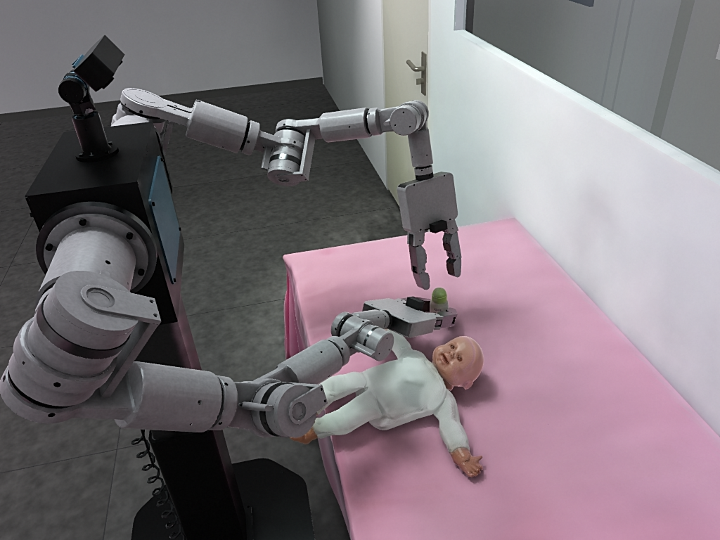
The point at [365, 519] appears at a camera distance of 3.8 feet.
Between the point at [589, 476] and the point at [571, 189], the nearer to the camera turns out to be the point at [589, 476].
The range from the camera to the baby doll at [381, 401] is 4.4 feet.
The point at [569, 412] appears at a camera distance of 4.4 feet.
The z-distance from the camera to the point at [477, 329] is 5.3 feet.
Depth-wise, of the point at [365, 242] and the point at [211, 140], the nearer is the point at [211, 140].
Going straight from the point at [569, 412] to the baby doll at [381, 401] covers 1.4 feet.
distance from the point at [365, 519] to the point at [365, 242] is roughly 3.4 feet
